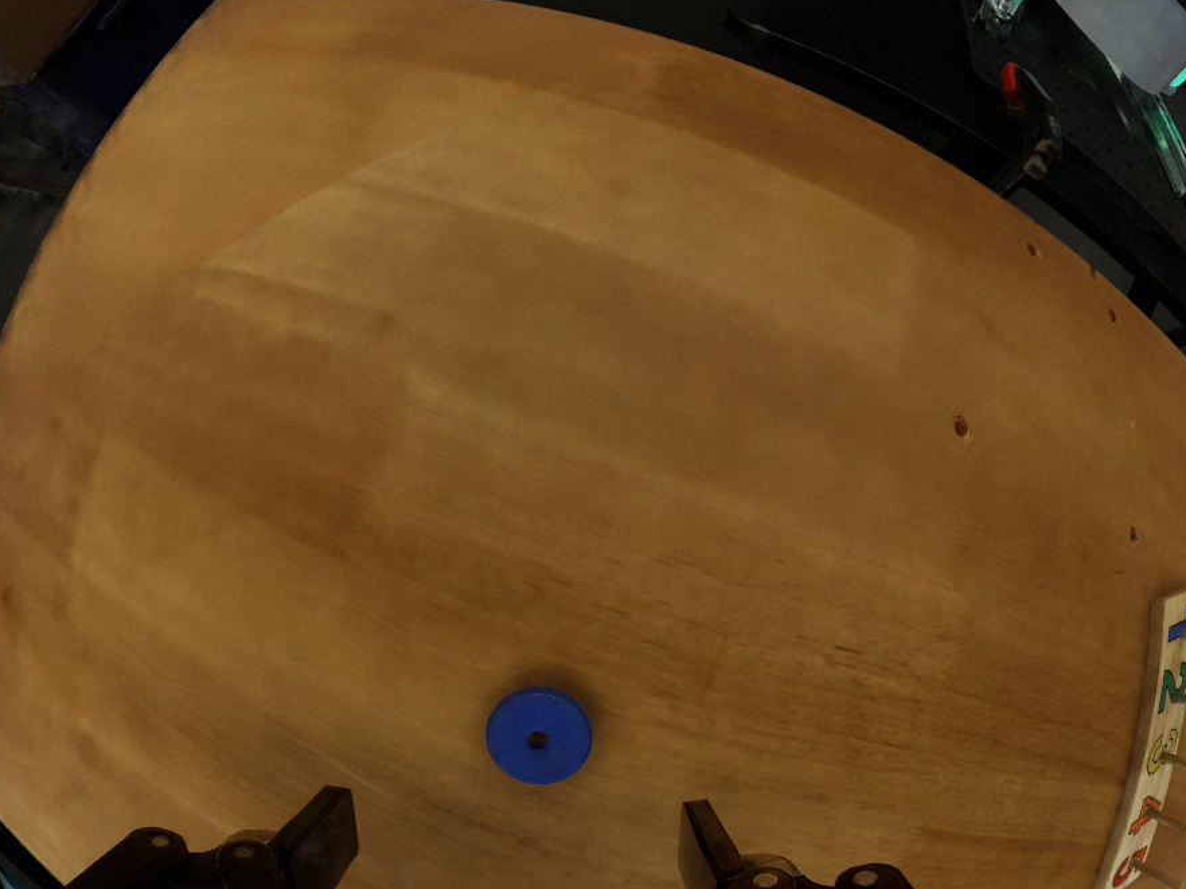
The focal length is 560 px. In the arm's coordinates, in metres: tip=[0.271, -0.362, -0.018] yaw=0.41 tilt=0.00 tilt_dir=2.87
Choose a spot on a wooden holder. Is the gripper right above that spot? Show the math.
Wooden holder: pixel (1165, 623)
Going straight down, the gripper lands at: (527, 753)
Offset right in the image ~ 0.365 m
Offset up in the image ~ 0.004 m
Image right, in the arm's axes = (cos(yaw), sin(yaw)) = (cos(0.41), sin(0.41)) = (0.917, 0.399)
Image up, in the arm's axes = (-sin(yaw), cos(yaw)) = (-0.399, 0.917)
Move = offset right * image right + offset up * image up = 0.365 * (0.917, 0.399) + 0.004 * (-0.399, 0.917) = (0.333, 0.149) m
Target = tip + move = (0.271, -0.362) + (0.333, 0.149) = (0.604, -0.213) m
Distance to move = sqrt(0.333**2 + 0.149**2) = 0.365 m
Lined up (within 0.02 m)? 0.365 >= 0.02, so no
